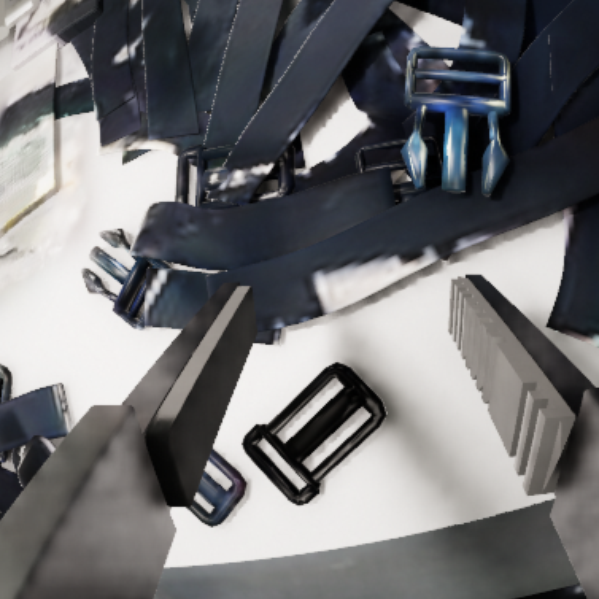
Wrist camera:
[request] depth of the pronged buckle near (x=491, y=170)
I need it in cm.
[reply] 11.5 centimeters
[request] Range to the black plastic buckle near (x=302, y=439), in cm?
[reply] 13.5 centimeters
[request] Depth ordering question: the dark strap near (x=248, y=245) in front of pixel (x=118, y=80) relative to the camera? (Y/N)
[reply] Y
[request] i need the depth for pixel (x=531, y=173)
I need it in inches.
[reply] 4.6 inches
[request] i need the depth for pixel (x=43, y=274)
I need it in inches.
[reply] 7.0 inches
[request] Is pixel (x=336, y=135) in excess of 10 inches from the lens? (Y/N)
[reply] N
